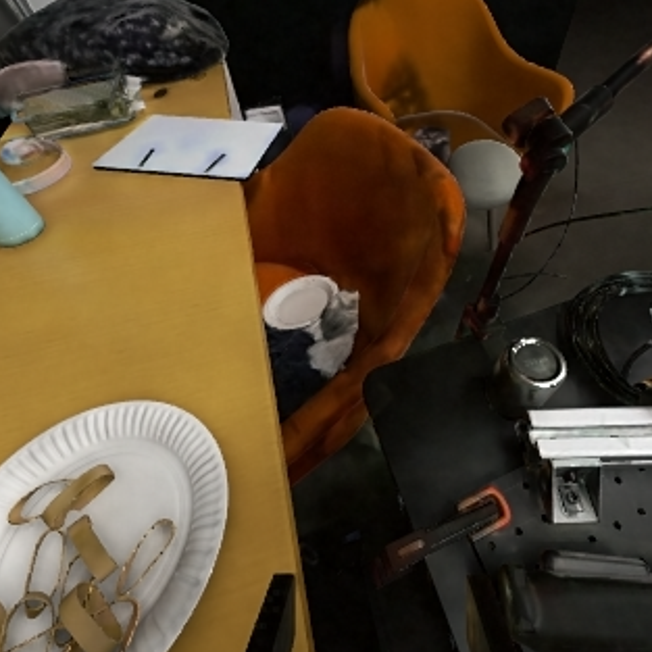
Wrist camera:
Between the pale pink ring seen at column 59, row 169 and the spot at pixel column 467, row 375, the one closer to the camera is the spot at pixel column 467, row 375.
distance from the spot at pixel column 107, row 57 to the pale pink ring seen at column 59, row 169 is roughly 396 mm
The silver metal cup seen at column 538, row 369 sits 303 mm from the camera.
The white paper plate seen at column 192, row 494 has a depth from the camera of 367 mm.
